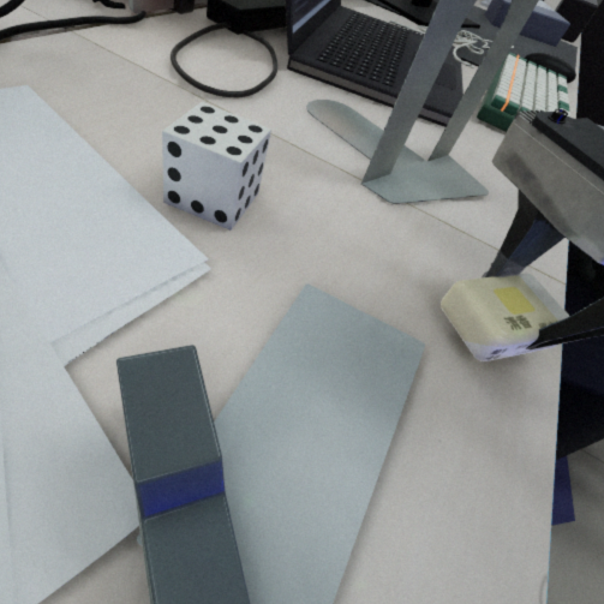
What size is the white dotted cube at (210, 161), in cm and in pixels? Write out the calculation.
True size ≈ 7.8 cm
Opposite edges: (189, 213), (230, 112)
Size in pixels = √((230 - 189)² + (213 - 112)²) = 109 px
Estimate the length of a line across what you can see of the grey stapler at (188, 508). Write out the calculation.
True size ≈ 2.9 cm
Opposite edges: (138, 518), (227, 502)
Size in pixels = √((227 - 138)² + (518 - 502)²) = 90 px
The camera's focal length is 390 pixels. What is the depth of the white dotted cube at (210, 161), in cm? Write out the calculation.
Depth = focal length × true size / size in pixels = 390 × 7.8 / 109 = 27.9 cm
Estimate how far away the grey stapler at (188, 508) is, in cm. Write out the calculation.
Depth = focal length × true size / size in pixels = 390 × 2.9 / 90 = 12.6 cm
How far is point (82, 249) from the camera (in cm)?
24.6
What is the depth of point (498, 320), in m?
0.236
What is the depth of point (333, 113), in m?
0.461
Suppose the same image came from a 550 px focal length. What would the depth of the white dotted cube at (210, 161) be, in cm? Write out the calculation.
Depth = focal length × true size / size in pixels = 550 × 7.8 / 109 = 39.4 cm
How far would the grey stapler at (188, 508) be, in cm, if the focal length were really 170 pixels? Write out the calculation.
Depth = focal length × true size / size in pixels = 170 × 2.9 / 90 = 5.5 cm
